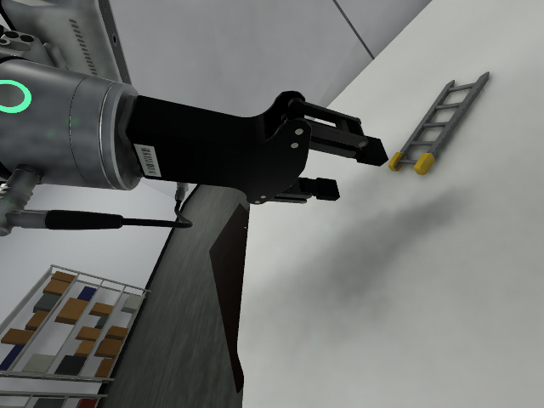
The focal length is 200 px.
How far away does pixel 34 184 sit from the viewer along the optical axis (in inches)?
3.38

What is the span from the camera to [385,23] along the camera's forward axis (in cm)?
36.2

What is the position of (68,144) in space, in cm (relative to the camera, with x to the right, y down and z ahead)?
(-8.5, -2.5, 8.4)

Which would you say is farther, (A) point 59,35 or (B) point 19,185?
(A) point 59,35

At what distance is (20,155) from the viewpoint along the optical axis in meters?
0.082

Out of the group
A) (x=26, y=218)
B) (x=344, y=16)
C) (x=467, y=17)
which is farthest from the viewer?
(x=344, y=16)

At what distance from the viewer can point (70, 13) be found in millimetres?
115

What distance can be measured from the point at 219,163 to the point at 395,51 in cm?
41.3

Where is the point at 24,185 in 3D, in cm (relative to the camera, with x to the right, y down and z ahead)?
(-10.0, -0.7, 8.2)

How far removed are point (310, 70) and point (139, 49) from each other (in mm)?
330

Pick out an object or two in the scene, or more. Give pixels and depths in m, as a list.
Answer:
- toy ladder (425, 164): 0.199 m

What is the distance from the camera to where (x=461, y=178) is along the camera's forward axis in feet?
0.585

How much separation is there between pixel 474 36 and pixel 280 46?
28.4 cm

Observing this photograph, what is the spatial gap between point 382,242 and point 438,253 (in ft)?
0.155

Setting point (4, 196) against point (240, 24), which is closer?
point (4, 196)

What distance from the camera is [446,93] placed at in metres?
0.225

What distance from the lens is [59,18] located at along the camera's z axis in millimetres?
113

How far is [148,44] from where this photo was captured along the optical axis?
0.378 m
